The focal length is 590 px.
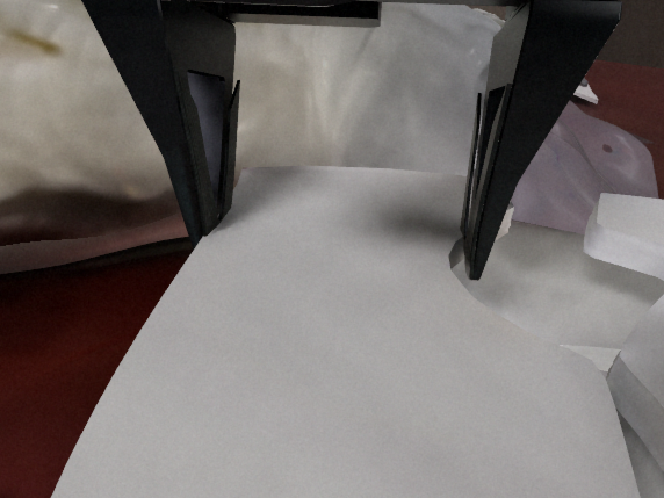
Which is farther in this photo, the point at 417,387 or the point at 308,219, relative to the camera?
the point at 308,219

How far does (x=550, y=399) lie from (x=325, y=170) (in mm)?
138

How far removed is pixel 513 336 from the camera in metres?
0.145

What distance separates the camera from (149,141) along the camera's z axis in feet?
0.899

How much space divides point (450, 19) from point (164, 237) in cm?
20.6

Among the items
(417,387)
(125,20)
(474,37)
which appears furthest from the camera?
(474,37)

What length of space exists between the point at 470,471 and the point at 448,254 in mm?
82

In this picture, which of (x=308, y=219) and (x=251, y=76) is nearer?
(x=308, y=219)

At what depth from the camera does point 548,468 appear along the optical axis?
11.0cm

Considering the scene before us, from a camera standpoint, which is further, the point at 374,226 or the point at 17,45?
the point at 17,45

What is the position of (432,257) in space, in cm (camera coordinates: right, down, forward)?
(3.0, 0.2, 17.9)

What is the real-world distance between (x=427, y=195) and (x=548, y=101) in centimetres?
7.5

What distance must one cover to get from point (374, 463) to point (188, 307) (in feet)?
0.218

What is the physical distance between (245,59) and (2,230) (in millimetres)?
136

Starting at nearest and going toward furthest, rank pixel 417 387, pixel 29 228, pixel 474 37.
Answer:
pixel 417 387, pixel 29 228, pixel 474 37

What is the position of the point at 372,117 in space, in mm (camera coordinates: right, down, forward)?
(22, -72, 329)

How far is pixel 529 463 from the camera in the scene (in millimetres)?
110

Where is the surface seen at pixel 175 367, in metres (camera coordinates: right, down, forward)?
(-0.035, 0.026, 0.132)

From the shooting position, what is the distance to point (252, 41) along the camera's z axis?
265mm

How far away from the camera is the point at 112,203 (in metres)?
0.290

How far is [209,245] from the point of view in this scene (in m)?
0.181

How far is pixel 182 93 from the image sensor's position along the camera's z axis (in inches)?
6.33

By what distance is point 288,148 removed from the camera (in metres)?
0.297
